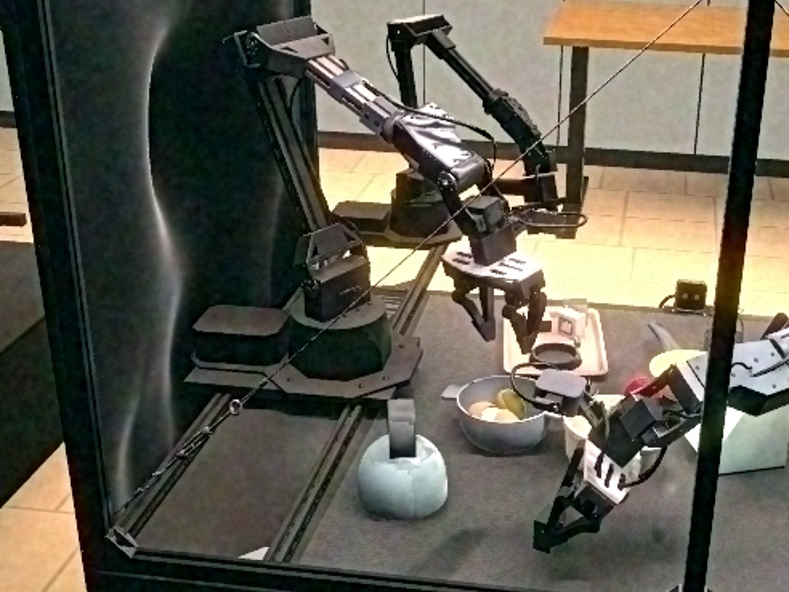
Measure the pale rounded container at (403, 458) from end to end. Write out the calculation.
Real size ≈ 13.3 cm
Opposite edges: (402, 399), (402, 521)
Apparent size = 521 - 399 = 122 px
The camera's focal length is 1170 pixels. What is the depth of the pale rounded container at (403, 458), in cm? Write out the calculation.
Depth = focal length · real size / apparent size = 1170 · 13.3 / 122 = 127.5 cm
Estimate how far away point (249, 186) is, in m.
1.624
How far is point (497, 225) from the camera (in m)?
1.323
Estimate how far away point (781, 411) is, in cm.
136.7
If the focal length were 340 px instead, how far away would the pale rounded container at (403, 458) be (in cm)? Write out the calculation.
Depth = focal length · real size / apparent size = 340 · 13.3 / 122 = 37.1 cm
